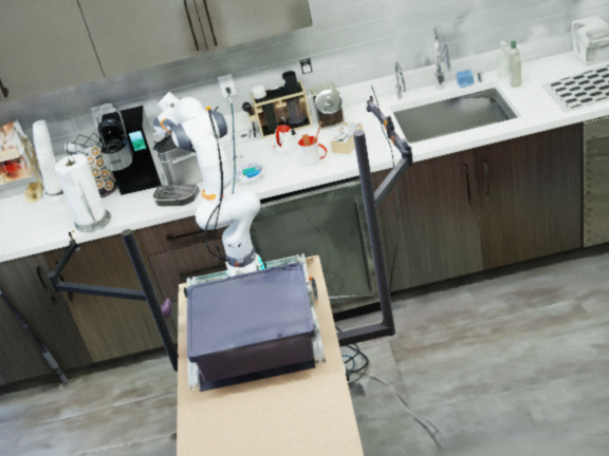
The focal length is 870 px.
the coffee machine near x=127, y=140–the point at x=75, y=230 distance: 0.5 metres
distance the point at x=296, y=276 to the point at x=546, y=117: 1.5 metres
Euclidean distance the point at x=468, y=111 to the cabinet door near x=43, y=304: 2.3 metres
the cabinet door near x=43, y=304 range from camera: 4.1 metres
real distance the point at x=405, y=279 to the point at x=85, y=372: 1.7 metres
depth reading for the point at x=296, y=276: 3.3 metres
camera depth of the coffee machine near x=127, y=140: 3.9 metres
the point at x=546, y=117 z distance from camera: 4.0 metres
